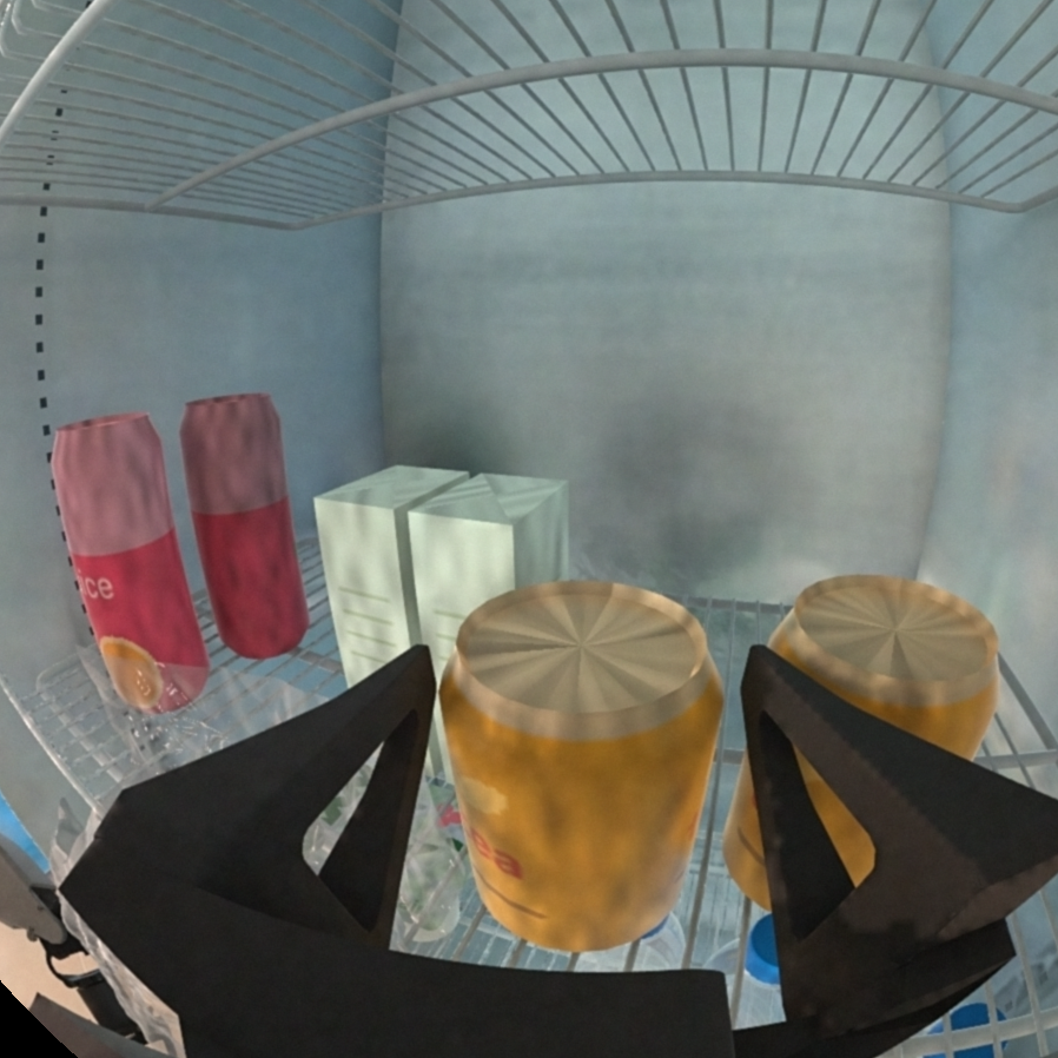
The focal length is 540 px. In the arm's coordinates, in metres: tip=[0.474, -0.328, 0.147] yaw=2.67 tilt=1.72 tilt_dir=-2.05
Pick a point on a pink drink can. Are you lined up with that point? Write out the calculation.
Pink drink can: at (129, 539)
Where the gripper would land if lowered straight down: (584, 875)
Gap right in the picture ≈ -0.181 m
Gap up in the picture ≈ 0.046 m
Picture right, in the arm's axes = (cos(yaw), sin(yaw)) = (cos(2.67), sin(2.67)) = (-0.891, 0.454)
Picture up, in the arm's axes = (-sin(yaw), cos(yaw)) = (-0.454, -0.891)
Move = gap right × picture right + gap up × picture up = -0.181 × (-0.891, 0.454) + 0.046 × (-0.454, -0.891) = (0.140, -0.123) m
New position = tip + move = (0.474, -0.328) + (0.140, -0.123) = (0.614, -0.451) m
Length of the move = √(0.140² + (-0.123)²) = 0.186 m
Lined up (within 0.02 m)? 0.186 ≥ 0.02, so no
